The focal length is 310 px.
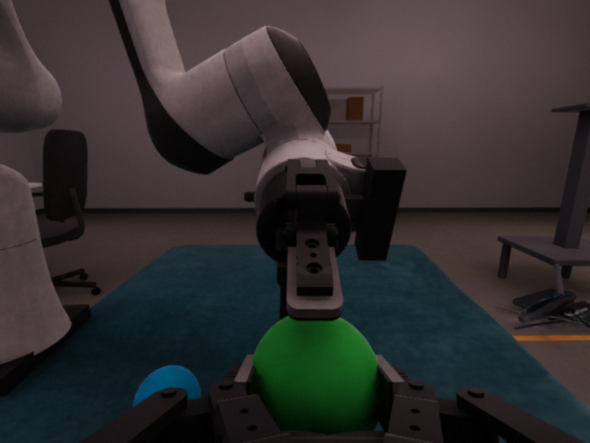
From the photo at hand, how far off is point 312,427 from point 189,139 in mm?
260

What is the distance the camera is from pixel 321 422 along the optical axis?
4.51 inches

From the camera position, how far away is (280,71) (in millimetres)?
265

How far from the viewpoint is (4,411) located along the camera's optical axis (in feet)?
1.075

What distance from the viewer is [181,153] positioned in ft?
0.985

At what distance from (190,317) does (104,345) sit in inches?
4.88

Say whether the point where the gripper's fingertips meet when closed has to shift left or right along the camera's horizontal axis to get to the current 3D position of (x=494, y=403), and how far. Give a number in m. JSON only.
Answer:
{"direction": "right", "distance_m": 0.055}

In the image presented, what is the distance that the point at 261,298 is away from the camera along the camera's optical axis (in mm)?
573

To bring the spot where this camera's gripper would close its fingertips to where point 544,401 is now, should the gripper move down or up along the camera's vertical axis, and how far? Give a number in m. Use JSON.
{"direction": "down", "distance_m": 0.123}

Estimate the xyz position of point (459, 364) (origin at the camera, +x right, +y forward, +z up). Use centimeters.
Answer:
(21.5, 39.8, -18.6)

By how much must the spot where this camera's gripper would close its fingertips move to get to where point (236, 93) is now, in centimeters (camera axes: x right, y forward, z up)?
(-6.1, 12.4, 19.1)

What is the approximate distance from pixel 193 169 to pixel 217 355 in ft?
0.838

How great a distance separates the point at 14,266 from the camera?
14.76 inches

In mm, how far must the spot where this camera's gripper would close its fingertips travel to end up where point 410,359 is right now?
314

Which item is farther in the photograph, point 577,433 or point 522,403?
point 522,403

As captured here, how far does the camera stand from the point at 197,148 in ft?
0.984

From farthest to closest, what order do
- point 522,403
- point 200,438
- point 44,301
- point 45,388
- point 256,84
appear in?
1. point 44,301
2. point 45,388
3. point 522,403
4. point 256,84
5. point 200,438

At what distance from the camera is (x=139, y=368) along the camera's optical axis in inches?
15.43

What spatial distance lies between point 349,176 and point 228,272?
19.62 inches

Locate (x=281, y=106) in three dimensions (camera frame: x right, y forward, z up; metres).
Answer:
(-0.012, 0.280, 0.105)

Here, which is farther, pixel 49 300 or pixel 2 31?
pixel 49 300

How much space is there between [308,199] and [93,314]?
0.541m

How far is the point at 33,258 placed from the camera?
1.305 ft

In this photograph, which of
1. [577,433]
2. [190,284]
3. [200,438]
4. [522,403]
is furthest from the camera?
[190,284]

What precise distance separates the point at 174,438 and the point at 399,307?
1.651ft

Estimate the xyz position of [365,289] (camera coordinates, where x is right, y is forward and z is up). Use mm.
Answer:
(140, 610, -136)

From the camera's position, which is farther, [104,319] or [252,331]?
[104,319]
